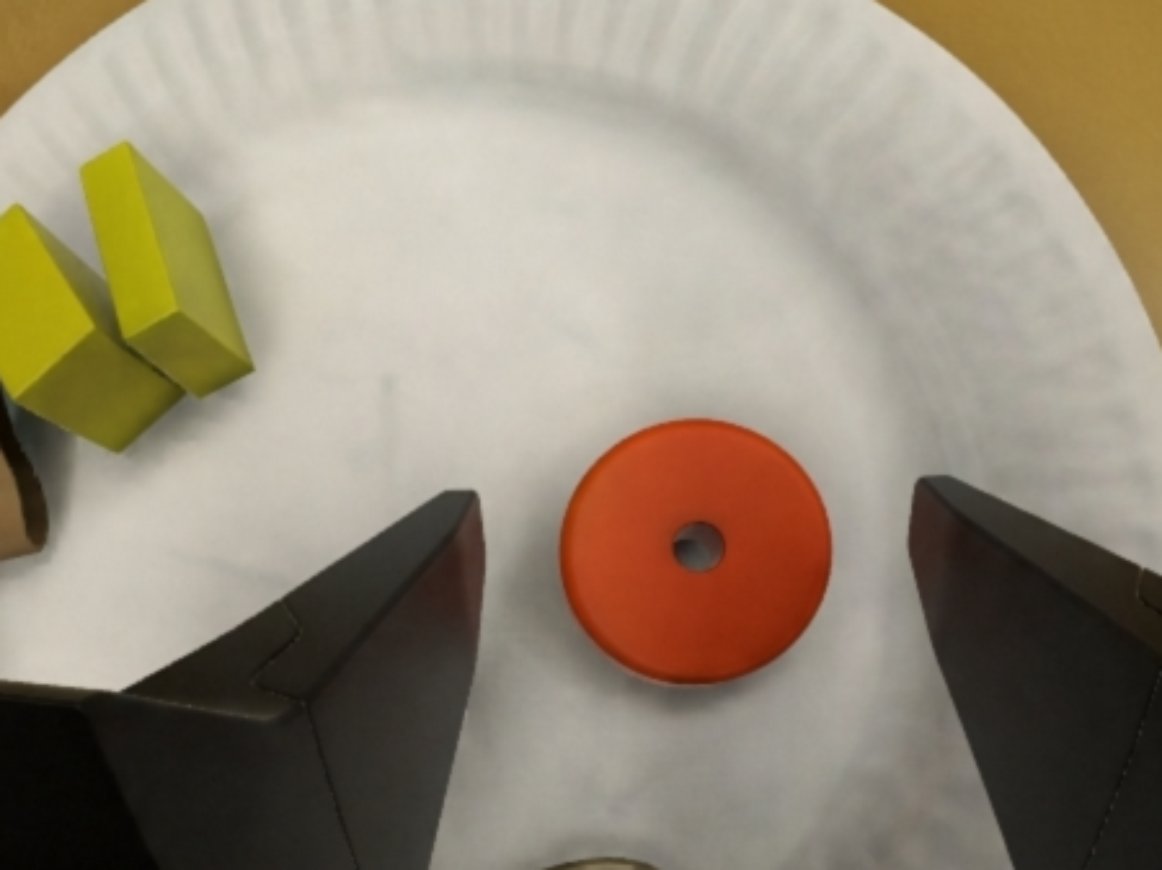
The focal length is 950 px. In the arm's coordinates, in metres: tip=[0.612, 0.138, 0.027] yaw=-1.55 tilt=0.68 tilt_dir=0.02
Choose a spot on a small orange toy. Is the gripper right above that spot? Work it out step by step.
Small orange toy: pixel (659, 486)
Going straight down, the gripper lands at: (688, 550)
Gap right in the picture ≈ -0.004 m
Gap up in the picture ≈ 0.007 m
Picture right, in the arm's axes = (cos(yaw), sin(yaw)) = (cos(-1.55), sin(-1.55)) = (0.021, -1.000)
Picture up, in the arm's axes = (-sin(yaw), cos(yaw)) = (1.000, 0.021)
Move = gap right × picture right + gap up × picture up = -0.004 × (0.021, -1.000) + 0.007 × (1.000, 0.021) = (0.007, 0.004) m
New position = tip + move = (0.612, 0.138) + (0.007, 0.004) = (0.619, 0.142) m
Length of the move = √(0.007² + 0.004²) = 0.008 m
Lined up (within 0.02 m)? 0.008 < 0.02, so yes
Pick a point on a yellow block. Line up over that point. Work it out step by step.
Yellow block: pixel (171, 269)
Going straight down, the gripper lands at: (688, 550)
Gap right in the picture ≈ -0.071 m
Gap up in the picture ≈ 0.035 m
Picture right, in the arm's axes = (cos(yaw), sin(yaw)) = (cos(-1.55), sin(-1.55)) = (0.021, -1.000)
Picture up, in the arm's axes = (-sin(yaw), cos(yaw)) = (1.000, 0.021)
Move = gap right × picture right + gap up × picture up = -0.071 × (0.021, -1.000) + 0.035 × (1.000, 0.021) = (0.034, 0.072) m
New position = tip + move = (0.612, 0.138) + (0.034, 0.072) = (0.646, 0.210) m
Length of the move = √(0.034² + 0.072²) = 0.080 m
Already lined up (within 0.02 m)? 0.080 ≥ 0.02, so no
